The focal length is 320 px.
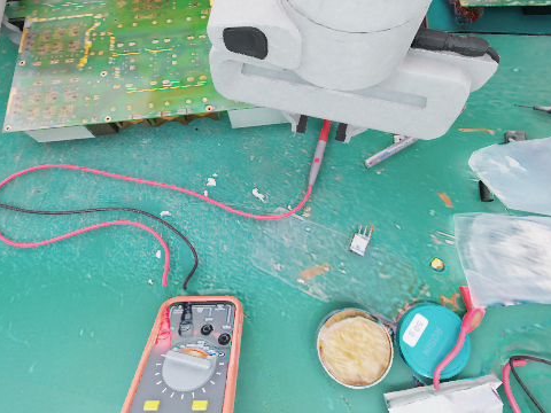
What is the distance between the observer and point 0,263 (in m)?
0.337

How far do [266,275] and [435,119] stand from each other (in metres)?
0.207

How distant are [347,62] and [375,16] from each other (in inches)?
1.18

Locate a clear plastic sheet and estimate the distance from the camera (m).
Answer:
(302, 254), 0.329 m

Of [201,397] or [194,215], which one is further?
[194,215]

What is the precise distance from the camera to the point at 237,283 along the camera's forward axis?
12.74 inches

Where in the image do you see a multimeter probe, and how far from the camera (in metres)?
(320, 153), 0.356 metres

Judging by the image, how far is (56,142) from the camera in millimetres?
381

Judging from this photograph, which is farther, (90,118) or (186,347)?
(90,118)

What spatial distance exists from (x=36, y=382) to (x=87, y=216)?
0.547 feet

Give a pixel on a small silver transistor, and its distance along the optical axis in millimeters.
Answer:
(358,243), 326 millimeters

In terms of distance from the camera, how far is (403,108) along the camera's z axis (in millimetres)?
245

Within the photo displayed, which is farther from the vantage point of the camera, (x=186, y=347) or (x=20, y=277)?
(x=20, y=277)

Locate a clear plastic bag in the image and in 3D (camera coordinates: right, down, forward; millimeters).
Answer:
(524, 264), at (240, 56, 309)

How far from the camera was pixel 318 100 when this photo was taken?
10.26 inches

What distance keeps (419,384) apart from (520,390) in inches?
3.49

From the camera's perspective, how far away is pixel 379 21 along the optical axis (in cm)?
15.7

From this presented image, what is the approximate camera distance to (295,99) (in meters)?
0.266

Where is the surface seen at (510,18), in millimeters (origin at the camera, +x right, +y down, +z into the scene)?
(307, -245, 419)

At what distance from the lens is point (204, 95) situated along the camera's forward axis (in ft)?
1.149

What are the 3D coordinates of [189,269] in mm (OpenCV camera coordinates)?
(-89, 65, 330)
